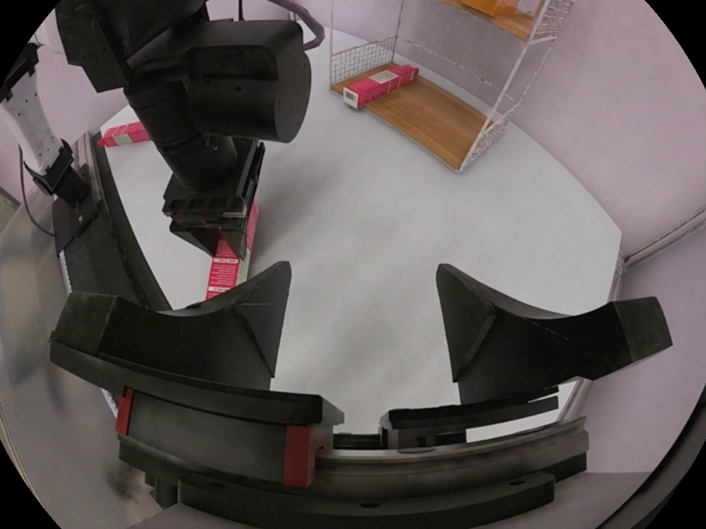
depth check: pixel (308, 3) beyond pixel (420, 205)?

Yes

From the pink toothpaste box at pixel (120, 132), how far is pixel (537, 281)?

About 81.6 cm

Given pixel (120, 94) and the pink toothpaste box at pixel (120, 132), return the one closer to the camera.

The pink toothpaste box at pixel (120, 132)

How far does pixel (446, 410) lie from the point of view of this shot?

About 6.9 cm

